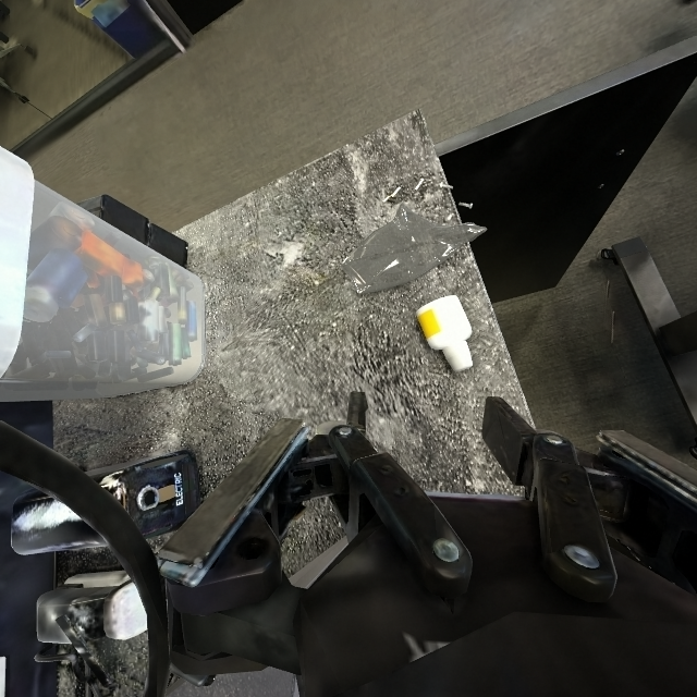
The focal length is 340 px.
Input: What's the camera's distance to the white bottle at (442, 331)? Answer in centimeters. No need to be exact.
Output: 31cm
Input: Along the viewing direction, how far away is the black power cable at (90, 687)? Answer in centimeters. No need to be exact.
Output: 40cm
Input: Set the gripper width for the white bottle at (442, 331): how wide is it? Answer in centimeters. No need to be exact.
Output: 4cm
